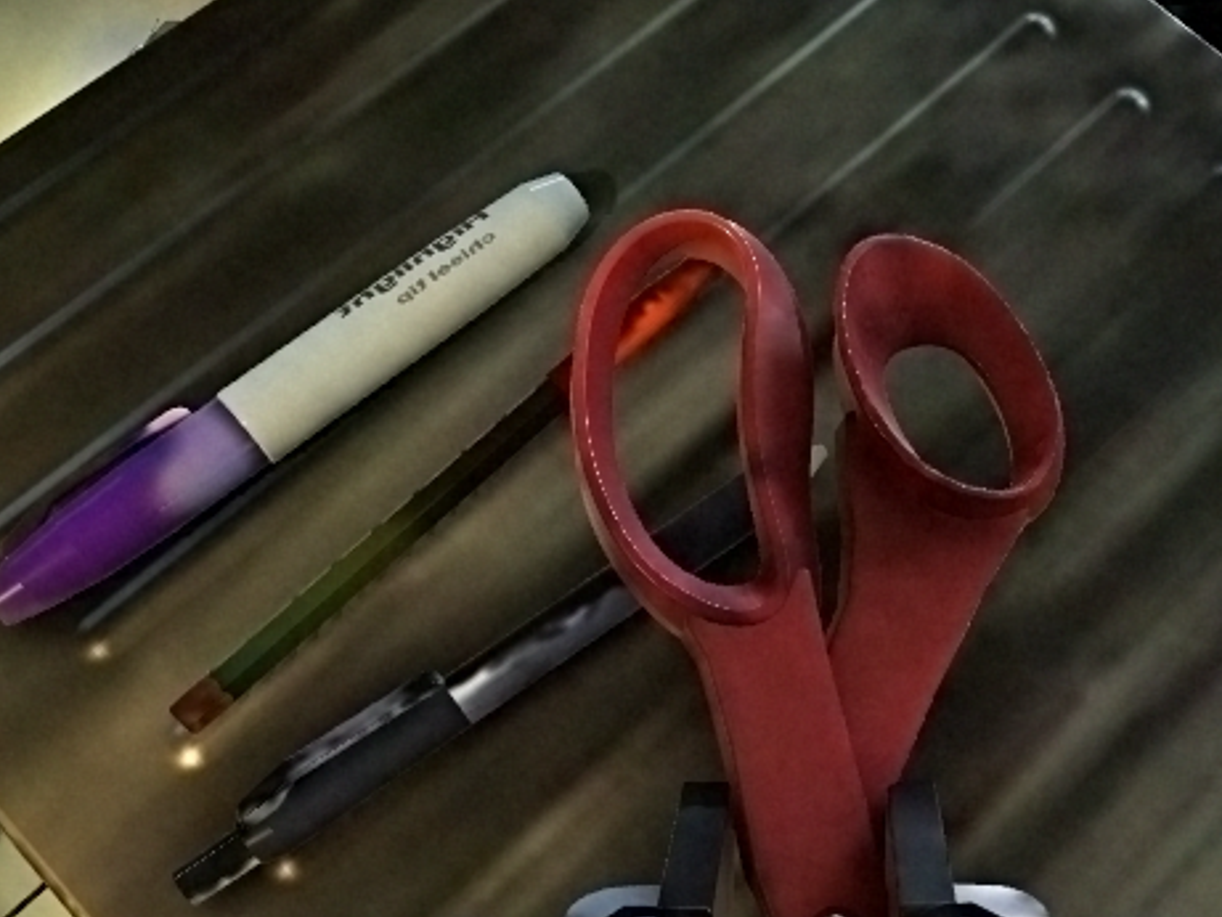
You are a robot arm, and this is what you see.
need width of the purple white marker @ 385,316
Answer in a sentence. The width across the purple white marker @ 385,316 works out to 1.6 cm.
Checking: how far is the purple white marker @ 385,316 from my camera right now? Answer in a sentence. Looking through the camera, the purple white marker @ 385,316 is about 29.1 cm away.
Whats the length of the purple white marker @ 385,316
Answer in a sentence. From one end to the other, the purple white marker @ 385,316 is roughly 8.1 cm.
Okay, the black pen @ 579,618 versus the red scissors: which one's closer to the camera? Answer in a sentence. From the camera's viewpoint, the closer of the black pen @ 579,618 and the red scissors is the red scissors.
